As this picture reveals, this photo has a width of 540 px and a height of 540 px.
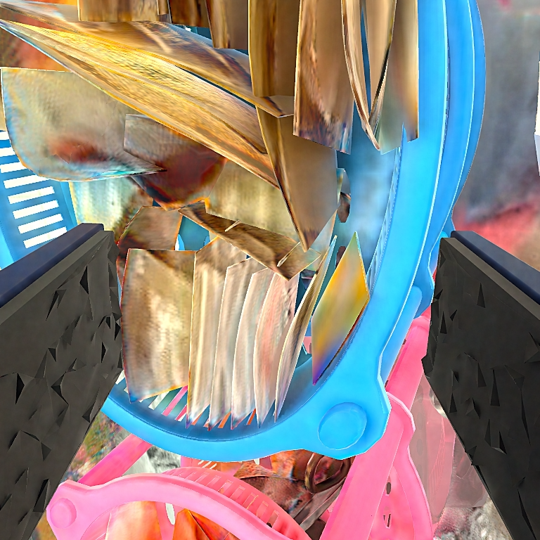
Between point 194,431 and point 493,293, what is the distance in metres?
0.202

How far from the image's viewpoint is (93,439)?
70.65 inches

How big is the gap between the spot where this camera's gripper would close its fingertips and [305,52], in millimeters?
88

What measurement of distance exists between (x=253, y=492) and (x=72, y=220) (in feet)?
0.561

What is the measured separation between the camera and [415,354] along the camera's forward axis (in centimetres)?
42.3

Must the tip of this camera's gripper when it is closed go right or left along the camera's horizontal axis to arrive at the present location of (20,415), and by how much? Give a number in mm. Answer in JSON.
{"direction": "left", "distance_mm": 27}

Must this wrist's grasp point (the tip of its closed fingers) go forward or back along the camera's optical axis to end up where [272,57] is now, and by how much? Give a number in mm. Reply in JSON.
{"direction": "forward", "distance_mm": 73}

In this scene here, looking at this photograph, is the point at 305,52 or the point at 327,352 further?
the point at 327,352

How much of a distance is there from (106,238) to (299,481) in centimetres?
37.8

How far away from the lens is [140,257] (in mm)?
224

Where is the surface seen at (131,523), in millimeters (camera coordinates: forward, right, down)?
(313, -82, 149)

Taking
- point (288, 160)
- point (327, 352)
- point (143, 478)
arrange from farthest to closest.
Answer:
point (143, 478) > point (327, 352) > point (288, 160)

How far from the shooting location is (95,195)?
249 millimetres

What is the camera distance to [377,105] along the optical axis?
16.7 cm

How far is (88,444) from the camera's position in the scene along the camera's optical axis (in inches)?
69.97

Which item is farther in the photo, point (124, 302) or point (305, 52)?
point (124, 302)

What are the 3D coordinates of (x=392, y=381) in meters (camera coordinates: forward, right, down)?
(0.382, 0.088, 0.080)

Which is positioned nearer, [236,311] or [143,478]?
[236,311]

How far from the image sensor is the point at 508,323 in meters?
0.061

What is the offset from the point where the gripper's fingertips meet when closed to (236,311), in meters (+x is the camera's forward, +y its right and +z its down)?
(0.134, -0.015, 0.012)

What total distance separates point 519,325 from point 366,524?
0.243 metres

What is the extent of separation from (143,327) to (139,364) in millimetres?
18

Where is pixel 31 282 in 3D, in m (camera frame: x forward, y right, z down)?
(0.062, -0.028, 0.001)

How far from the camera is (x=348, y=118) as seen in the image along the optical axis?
0.193m

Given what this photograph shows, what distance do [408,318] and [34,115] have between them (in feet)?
0.648

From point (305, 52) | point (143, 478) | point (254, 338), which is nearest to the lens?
point (305, 52)

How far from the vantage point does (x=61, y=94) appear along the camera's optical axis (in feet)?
0.663
